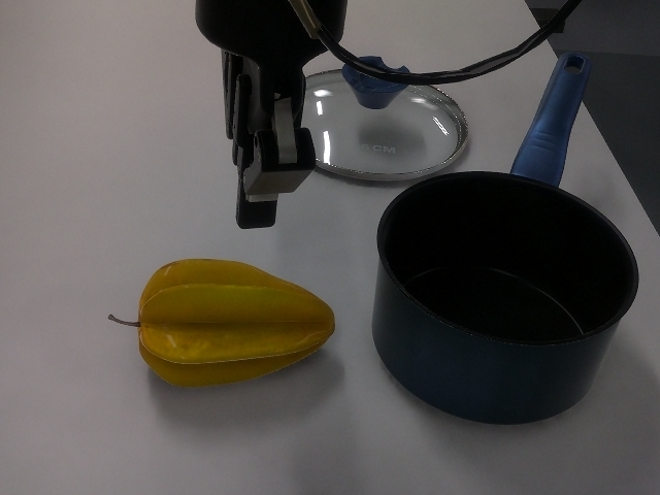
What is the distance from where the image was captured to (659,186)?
7.407 ft

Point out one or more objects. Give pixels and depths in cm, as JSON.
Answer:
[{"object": "yellow star fruit", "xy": [189, 328], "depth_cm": 65.6}, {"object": "saucepan", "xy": [517, 344], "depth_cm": 62.6}]

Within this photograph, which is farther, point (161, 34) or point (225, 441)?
point (161, 34)

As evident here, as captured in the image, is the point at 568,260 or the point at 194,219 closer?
the point at 568,260

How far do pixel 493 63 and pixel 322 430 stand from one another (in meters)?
0.308

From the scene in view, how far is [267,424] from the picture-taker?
0.669 m

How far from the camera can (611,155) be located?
94.3 centimetres

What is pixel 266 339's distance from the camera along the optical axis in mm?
664

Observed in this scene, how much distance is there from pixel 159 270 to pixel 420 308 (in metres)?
0.168

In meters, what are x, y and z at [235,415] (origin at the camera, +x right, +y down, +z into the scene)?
(-0.060, 0.107, 0.672)

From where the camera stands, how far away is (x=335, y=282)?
2.555 feet

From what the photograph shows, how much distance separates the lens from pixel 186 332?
0.653 metres

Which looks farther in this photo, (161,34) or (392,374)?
(161,34)

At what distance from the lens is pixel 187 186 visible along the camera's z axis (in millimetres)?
852

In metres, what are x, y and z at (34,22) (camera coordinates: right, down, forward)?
(-0.288, -0.219, 1.033)

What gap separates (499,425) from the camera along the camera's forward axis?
68.5 centimetres

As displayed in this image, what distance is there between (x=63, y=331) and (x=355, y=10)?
542 millimetres

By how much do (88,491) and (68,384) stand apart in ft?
0.285
